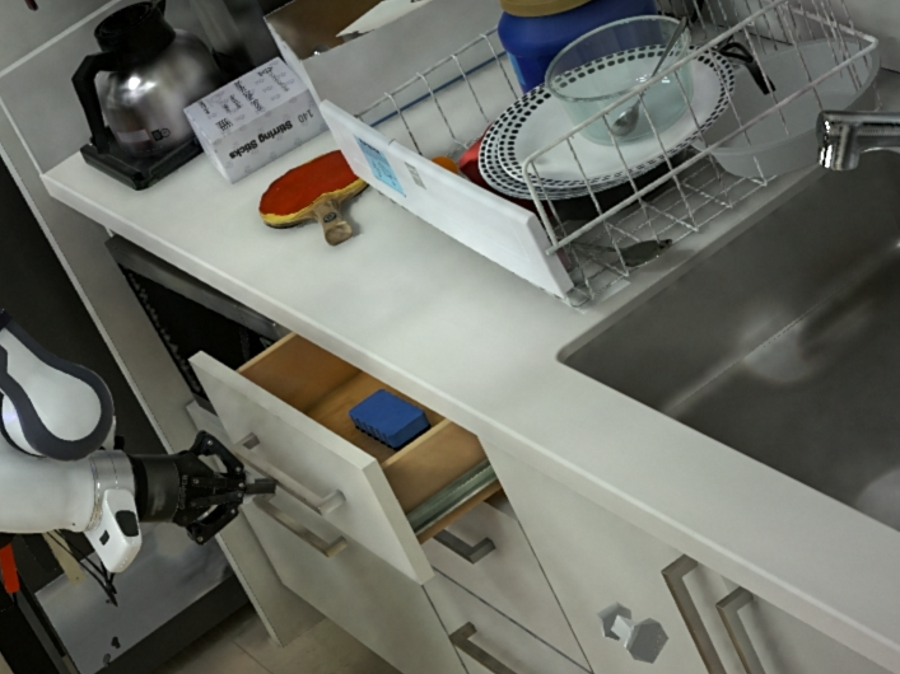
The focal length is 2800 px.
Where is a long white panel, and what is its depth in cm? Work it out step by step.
Pixel: (442, 195)
Edge pixels: (419, 217), (854, 29)
Size in pixels = √((854 - 419)² + (217 - 29)²) = 474 px
Actual size ≈ 50.4 cm
Distance = focal length · actual size / size in pixels = 2800 · 50.4 / 474 = 297.7 cm
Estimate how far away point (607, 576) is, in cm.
282.9
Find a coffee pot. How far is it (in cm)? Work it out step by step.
Pixel: (131, 43)
Edge pixels: (84, 111), (208, 49)
Size in pixels = √((208 - 84)² + (111 - 49)²) = 139 px
Actual size ≈ 18.8 cm
Distance = focal length · actual size / size in pixels = 2800 · 18.8 / 139 = 378.7 cm
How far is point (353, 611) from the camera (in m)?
3.914
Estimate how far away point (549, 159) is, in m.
2.984
